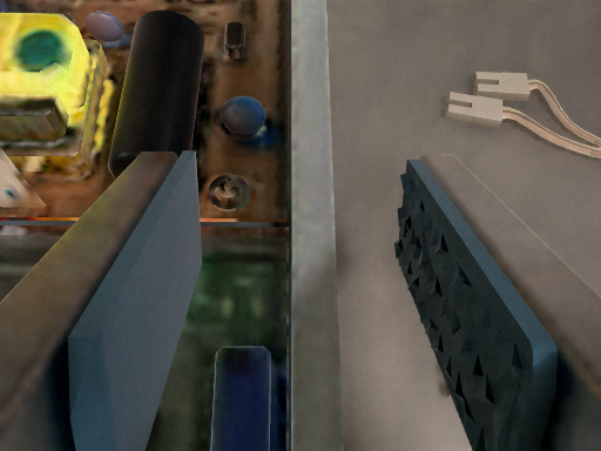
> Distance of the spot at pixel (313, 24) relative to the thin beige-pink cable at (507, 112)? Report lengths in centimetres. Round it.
6
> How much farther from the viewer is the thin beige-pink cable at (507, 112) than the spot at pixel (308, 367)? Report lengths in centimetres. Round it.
6
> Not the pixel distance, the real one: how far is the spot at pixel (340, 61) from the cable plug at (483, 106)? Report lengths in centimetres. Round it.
4
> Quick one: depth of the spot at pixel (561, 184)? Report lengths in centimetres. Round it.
13
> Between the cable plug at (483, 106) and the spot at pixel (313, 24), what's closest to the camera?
spot at pixel (313, 24)
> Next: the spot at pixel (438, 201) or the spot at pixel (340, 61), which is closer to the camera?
spot at pixel (438, 201)
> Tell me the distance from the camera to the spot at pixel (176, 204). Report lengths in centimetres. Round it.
8
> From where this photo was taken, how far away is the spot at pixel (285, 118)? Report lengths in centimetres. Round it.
13
